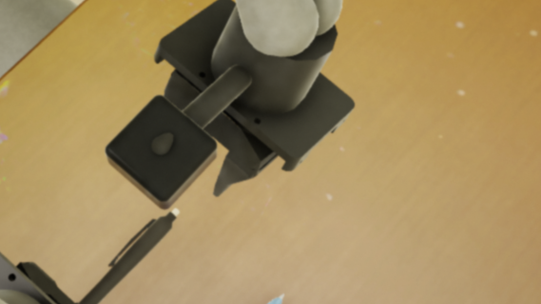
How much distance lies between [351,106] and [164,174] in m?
0.134

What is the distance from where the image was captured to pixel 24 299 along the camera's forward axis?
1.765 ft

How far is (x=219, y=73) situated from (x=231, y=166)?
0.057m

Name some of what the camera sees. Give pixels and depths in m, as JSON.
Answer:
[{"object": "black mechanical pencil", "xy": [142, 248], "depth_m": 0.662}]

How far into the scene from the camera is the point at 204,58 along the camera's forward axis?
59.2 centimetres

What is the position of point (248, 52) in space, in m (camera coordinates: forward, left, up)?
(0.555, 0.011, 0.052)

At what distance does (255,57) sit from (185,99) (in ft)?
0.196

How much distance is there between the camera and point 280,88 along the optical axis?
567 mm

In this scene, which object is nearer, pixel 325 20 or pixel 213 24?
pixel 325 20

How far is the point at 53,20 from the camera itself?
104.4 cm

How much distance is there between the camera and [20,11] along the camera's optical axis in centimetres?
104.3

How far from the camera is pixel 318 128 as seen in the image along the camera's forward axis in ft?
1.937

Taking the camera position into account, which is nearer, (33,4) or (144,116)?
(144,116)

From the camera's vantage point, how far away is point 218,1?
0.623 m

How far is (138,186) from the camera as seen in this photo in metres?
0.537

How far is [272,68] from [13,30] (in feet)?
1.793

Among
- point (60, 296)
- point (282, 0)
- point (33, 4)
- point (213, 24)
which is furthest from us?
point (33, 4)

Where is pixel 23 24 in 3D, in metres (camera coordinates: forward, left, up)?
(1.039, 0.240, 0.124)
